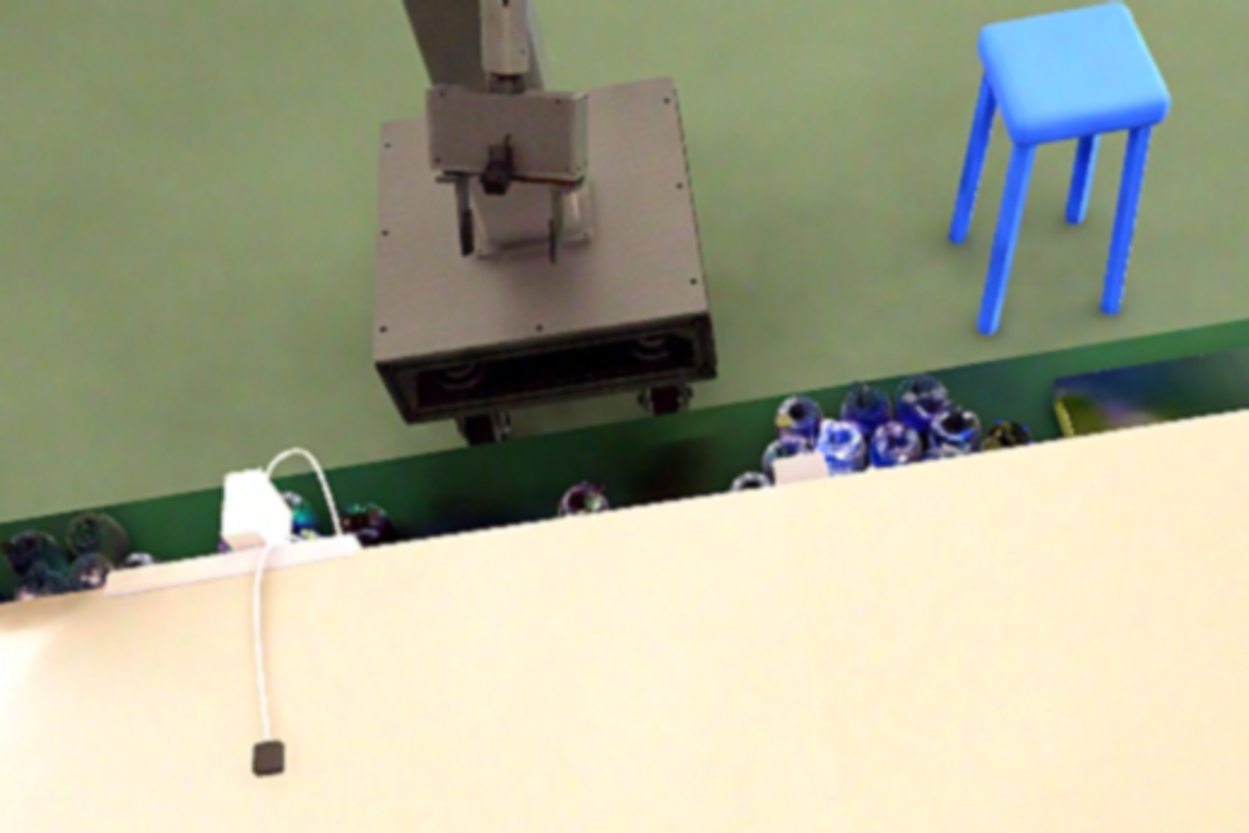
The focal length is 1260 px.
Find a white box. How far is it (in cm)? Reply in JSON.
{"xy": [253, 528], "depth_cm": 79.2}
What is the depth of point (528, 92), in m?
1.32
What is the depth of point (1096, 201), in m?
2.45
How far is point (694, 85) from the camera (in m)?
2.74
